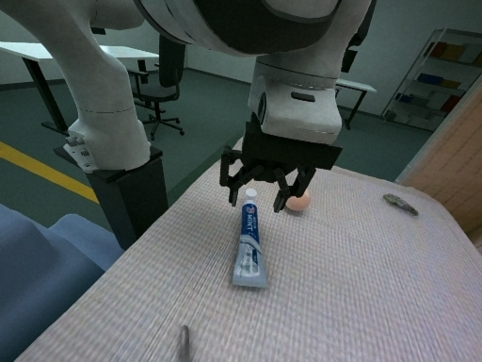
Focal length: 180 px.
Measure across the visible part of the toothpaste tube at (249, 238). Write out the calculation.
Actual size: about 19.7 cm
Edge pixels: (249, 188), (249, 286)
Size in the image = 286 - 188 = 98 px
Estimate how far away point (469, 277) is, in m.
0.376
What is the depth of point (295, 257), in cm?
35.0
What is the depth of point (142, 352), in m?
0.220
